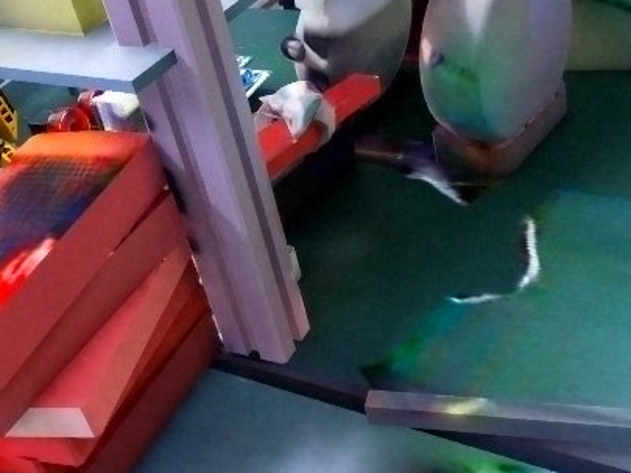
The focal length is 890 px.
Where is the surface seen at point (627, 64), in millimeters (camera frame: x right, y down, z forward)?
(442, -244, 1244)

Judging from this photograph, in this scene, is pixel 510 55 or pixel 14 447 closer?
pixel 14 447

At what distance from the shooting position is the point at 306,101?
3.440 ft

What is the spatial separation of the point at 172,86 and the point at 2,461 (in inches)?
13.83

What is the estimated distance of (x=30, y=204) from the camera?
0.734 metres

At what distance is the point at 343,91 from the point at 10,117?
435 mm

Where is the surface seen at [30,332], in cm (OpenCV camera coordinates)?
(-20.8, 7.0, 66.0)

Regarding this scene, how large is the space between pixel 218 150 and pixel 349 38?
46.1 cm

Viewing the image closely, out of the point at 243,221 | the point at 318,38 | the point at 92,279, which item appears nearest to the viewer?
the point at 92,279

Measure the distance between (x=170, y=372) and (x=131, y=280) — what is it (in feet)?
0.455

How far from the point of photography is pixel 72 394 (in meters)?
0.690

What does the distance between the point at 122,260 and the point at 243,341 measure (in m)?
0.206

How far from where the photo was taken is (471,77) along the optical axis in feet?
3.264

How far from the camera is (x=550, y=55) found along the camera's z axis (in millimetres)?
1116

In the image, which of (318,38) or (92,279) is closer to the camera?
(92,279)

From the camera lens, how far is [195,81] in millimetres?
723

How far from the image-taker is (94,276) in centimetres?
73.0

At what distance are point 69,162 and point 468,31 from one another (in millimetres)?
464

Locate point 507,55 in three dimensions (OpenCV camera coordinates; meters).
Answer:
(0.223, -0.211, 1.025)

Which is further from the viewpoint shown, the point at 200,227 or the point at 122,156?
the point at 200,227

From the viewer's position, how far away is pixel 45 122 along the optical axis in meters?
1.303

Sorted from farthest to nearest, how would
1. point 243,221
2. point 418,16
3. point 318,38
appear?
point 418,16 > point 318,38 > point 243,221

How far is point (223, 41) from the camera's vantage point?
742 mm
